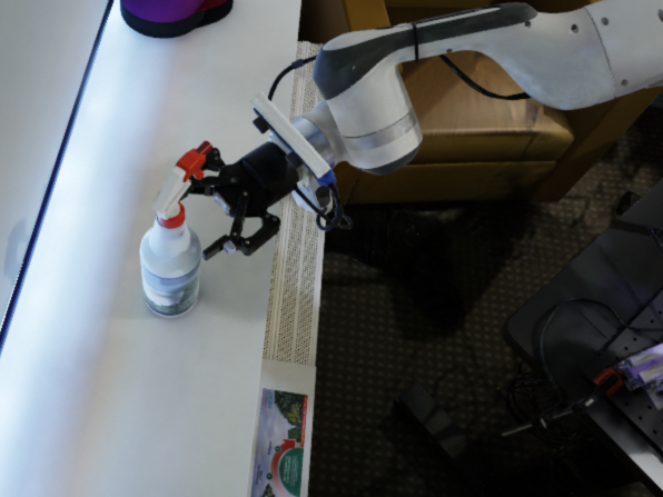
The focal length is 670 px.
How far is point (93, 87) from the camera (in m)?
1.236
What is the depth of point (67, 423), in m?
0.913
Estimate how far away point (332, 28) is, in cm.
166.0
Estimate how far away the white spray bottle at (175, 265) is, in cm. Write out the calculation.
Actual size ≈ 7.8 cm
Opposite edges: (141, 265), (199, 265)
Size in the image = 199 − 141 = 58 px
Distance = focal length × actual size ÷ size in the image = 670 × 7.8 ÷ 58 = 90.1 cm
